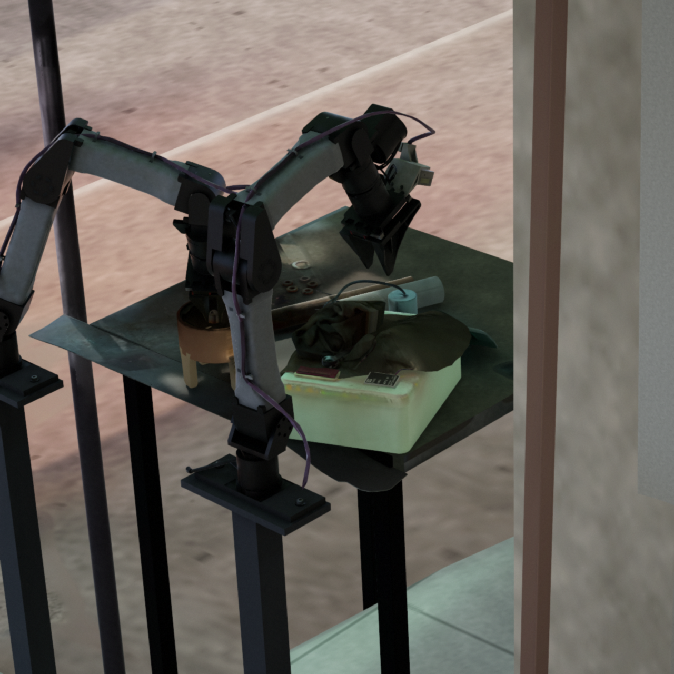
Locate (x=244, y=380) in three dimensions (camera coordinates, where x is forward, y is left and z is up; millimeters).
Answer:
(3535, 136, -65)

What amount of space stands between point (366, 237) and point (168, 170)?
35.8 cm

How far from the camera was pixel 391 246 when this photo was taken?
365.9 cm

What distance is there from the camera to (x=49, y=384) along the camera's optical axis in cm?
396.8

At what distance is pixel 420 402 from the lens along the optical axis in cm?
376.2

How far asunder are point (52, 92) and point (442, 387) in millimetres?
841

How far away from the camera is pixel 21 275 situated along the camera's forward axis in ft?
12.83

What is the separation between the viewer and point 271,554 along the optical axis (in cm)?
365.5

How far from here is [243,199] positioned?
134.91 inches

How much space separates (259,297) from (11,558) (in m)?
0.94

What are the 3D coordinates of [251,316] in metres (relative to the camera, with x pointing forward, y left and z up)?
(3.466, 0.122, 0.030)

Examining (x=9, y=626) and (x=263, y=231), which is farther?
(x=9, y=626)

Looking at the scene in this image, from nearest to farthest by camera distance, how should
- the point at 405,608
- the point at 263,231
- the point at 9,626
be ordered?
1. the point at 263,231
2. the point at 405,608
3. the point at 9,626

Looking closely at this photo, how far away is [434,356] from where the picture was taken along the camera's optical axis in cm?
377.3

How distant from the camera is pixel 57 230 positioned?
416.9 centimetres

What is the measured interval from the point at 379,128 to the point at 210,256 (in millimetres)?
341

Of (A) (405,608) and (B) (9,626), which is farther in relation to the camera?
(B) (9,626)
